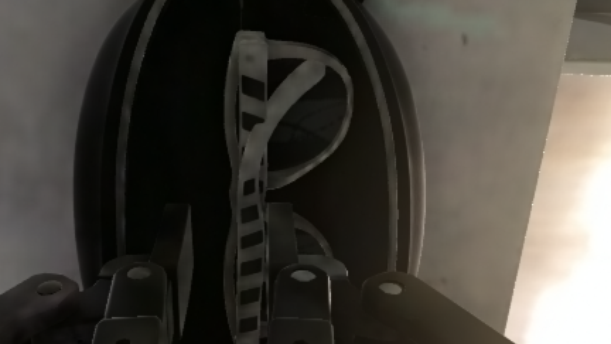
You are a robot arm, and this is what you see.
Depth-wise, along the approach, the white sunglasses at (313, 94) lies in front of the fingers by 1.4 inches.
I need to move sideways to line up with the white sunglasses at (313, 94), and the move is 1.1 inches to the right.
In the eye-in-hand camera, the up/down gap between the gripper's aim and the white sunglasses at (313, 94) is 1.4 inches up.
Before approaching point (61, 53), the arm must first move 2.5 inches to the left and 1.7 inches up.
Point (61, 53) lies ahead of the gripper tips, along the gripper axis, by 2.6 inches.
